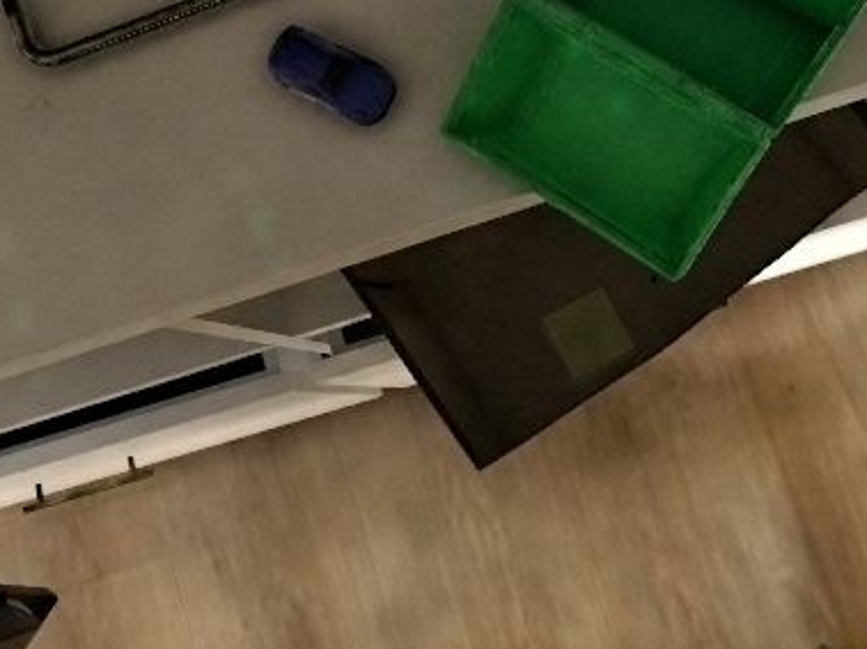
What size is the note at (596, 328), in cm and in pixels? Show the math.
True size: about 4.7 cm
Edge pixels: (559, 348), (618, 317)
Size in the image = sqrt((618 - 559)^2 + (348 - 317)^2) = 67 px
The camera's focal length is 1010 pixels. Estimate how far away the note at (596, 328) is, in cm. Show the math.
Depth = focal length * true size / size in the image = 1010 * 4.7 / 67 = 70.9 cm
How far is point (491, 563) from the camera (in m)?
1.10
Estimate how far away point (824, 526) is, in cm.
103.7
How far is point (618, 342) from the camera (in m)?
0.70
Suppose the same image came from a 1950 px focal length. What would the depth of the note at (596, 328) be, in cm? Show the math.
Depth = focal length * true size / size in the image = 1950 * 4.7 / 67 = 136.8 cm
